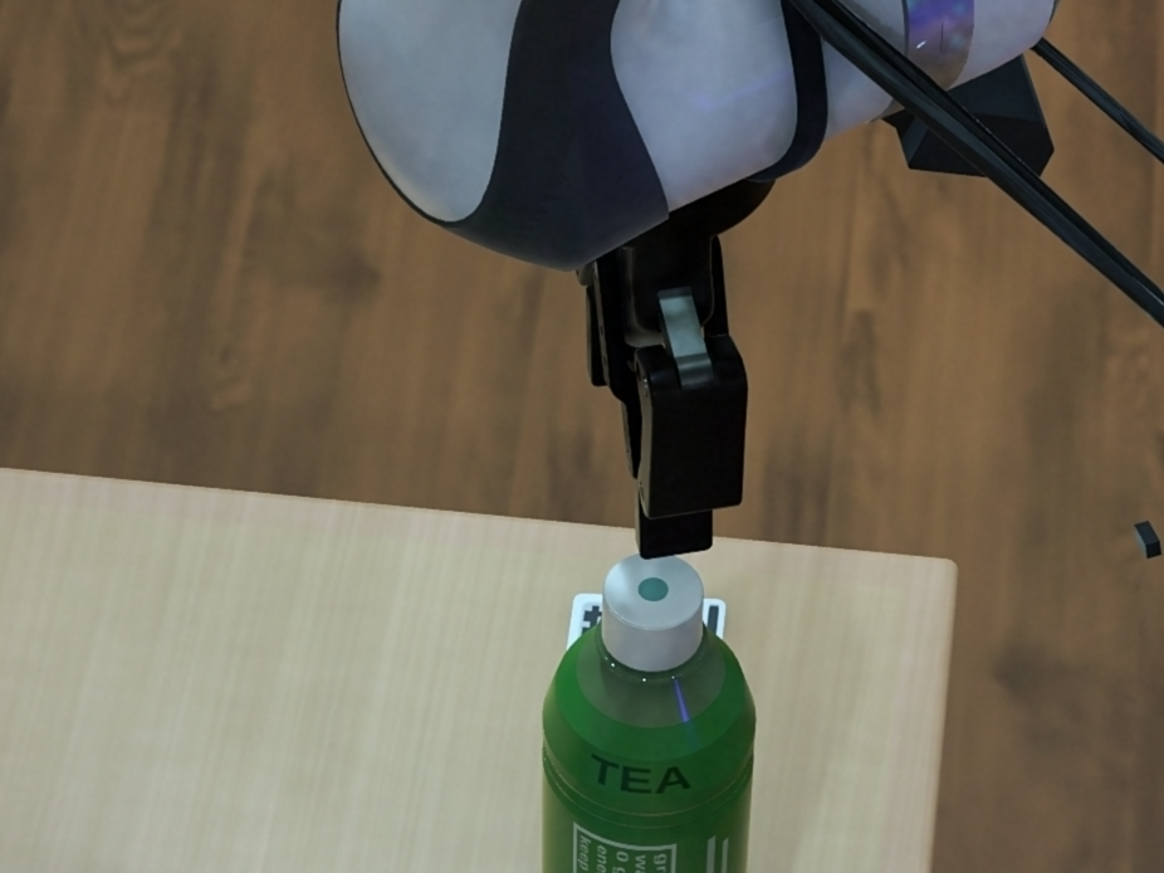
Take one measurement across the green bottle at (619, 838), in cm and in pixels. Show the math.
Real size ≈ 6.4 cm
Edges: (541, 836), (749, 843)
Size in pixels = sqrt((749 - 541)^2 + (843 - 836)^2) = 208 px
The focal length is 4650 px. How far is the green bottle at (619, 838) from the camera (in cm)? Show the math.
Distance = focal length * real size / size in pixels = 4650 * 6.4 / 208 = 143.1 cm
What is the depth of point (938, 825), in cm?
213.6
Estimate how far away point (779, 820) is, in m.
1.576
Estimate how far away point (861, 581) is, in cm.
164.6
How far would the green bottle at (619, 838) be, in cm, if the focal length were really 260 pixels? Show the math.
Distance = focal length * real size / size in pixels = 260 * 6.4 / 208 = 8.0 cm
